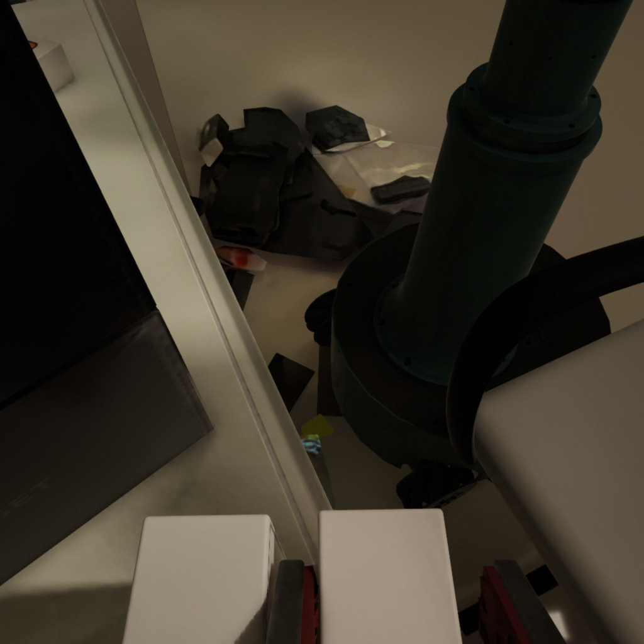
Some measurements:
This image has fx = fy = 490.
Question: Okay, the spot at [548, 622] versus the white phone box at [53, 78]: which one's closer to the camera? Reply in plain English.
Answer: The spot at [548, 622] sits closer.

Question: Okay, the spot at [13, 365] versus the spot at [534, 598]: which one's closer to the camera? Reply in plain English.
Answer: The spot at [534, 598] sits closer.

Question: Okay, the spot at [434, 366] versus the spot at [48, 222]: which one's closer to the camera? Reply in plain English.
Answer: The spot at [48, 222] sits closer.

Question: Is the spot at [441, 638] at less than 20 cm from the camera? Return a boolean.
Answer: True

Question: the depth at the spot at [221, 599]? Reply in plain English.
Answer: It's roughly 9.8 cm from the lens.

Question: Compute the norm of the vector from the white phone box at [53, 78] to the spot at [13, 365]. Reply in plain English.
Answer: Best guess: 35.5 cm.

